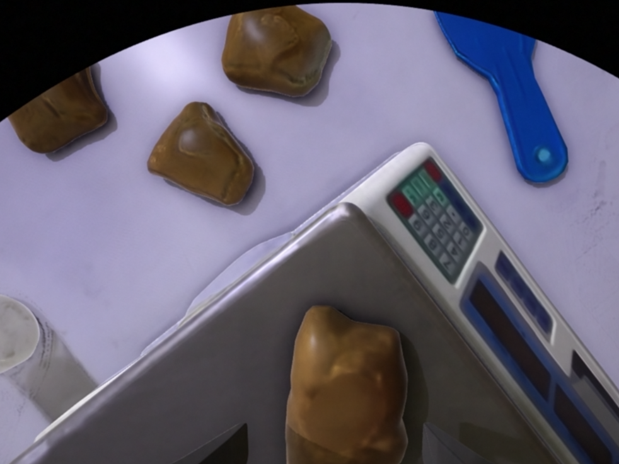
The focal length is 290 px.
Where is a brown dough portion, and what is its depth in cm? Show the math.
Pixel: (330, 434)
Edges: (289, 393), (406, 393)
Span in the image = 406 - 289 = 117 px
True span ≈ 4.8 cm
Distance from the camera = focal length * true span / span in the image = 290 * 4.8 / 117 = 11.9 cm
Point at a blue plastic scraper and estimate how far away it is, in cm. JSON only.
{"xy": [508, 51], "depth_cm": 22.3}
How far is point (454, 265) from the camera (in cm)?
17.7
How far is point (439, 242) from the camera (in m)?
0.18
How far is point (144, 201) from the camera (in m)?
0.25
